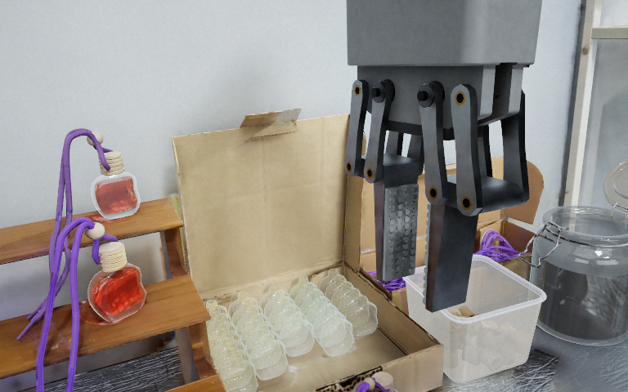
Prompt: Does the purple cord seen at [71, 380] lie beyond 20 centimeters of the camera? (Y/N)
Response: Y

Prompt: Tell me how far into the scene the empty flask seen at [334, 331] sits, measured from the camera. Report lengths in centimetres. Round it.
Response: 55

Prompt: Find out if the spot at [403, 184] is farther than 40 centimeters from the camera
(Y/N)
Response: N

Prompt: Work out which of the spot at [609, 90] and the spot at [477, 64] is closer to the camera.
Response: spot at [477, 64]

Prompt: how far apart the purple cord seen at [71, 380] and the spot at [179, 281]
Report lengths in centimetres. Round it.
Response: 12

